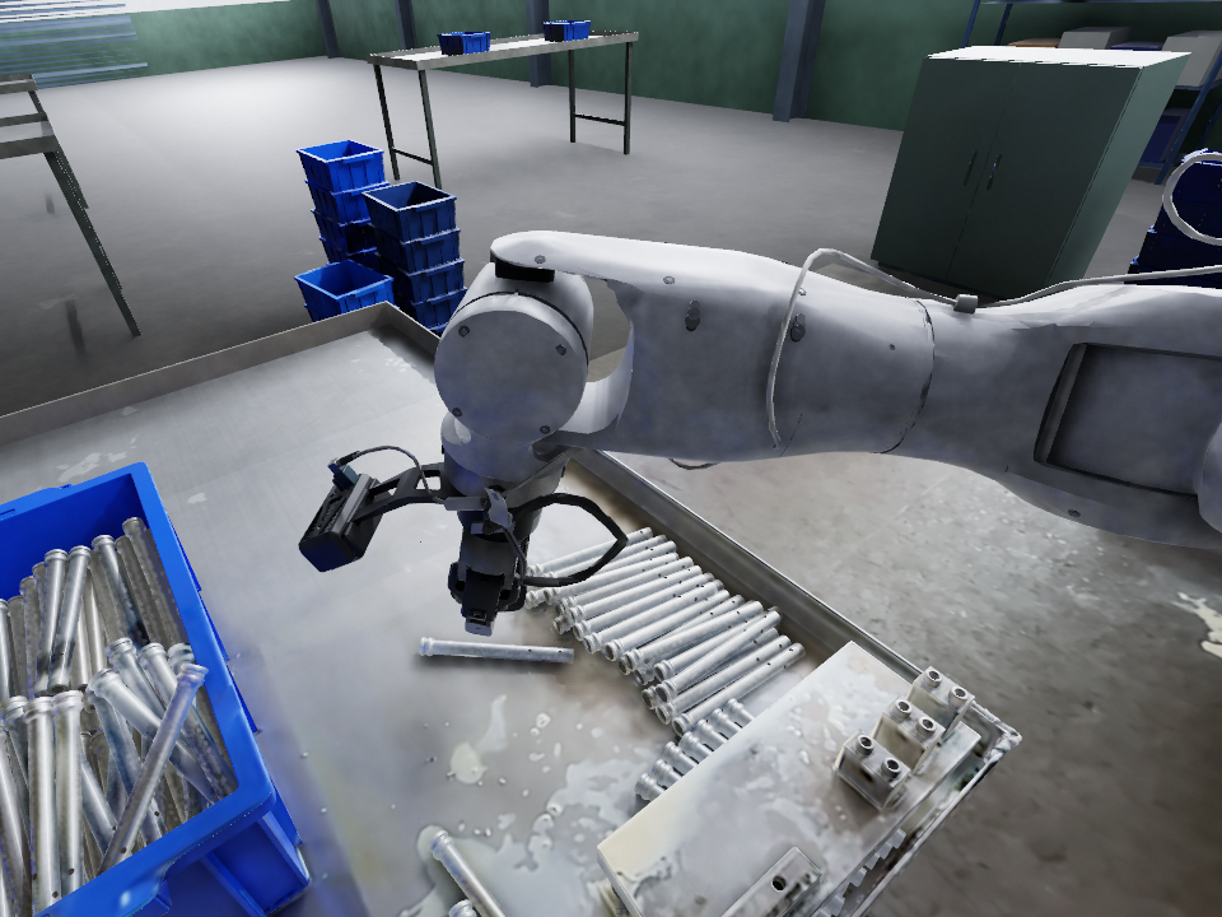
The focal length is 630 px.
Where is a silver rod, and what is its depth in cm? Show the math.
Location: (476, 651)
Endpoints: (418, 646), (574, 654)
Apparent size = sqrt((574 - 418)^2 + (654 - 646)^2) = 156 px
True size ≈ 12.9 cm
Depth = focal length * true size / apparent size = 630 * 12.9 / 156 = 52.1 cm
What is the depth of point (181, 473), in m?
0.76
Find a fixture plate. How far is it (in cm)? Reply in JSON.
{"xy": [740, 850], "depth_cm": 35.9}
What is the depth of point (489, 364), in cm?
30.0
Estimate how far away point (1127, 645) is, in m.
1.49
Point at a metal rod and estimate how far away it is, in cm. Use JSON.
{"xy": [68, 800], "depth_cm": 33.7}
